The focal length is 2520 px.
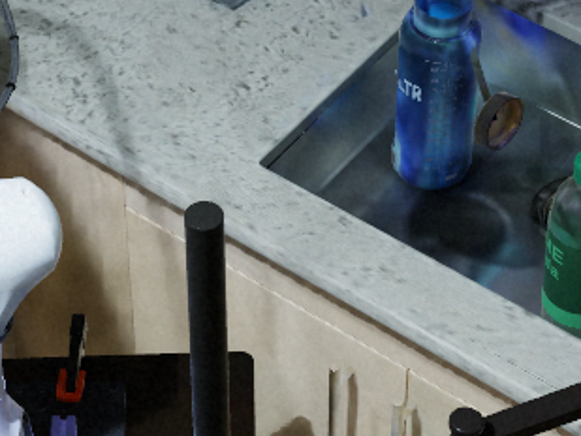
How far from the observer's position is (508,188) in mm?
3016

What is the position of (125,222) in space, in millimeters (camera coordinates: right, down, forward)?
(-195, 6, 2960)

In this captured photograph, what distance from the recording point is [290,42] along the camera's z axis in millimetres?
2957

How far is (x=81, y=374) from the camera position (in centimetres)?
270.7

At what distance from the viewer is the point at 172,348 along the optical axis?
3070 millimetres

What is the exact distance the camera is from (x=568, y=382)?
103.15 inches

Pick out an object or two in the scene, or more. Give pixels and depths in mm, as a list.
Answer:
- blue water bottle [439,89]: 2865 mm

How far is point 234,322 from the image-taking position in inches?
115.83

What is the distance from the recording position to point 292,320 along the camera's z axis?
2.86 meters

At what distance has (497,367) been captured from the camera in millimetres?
2634
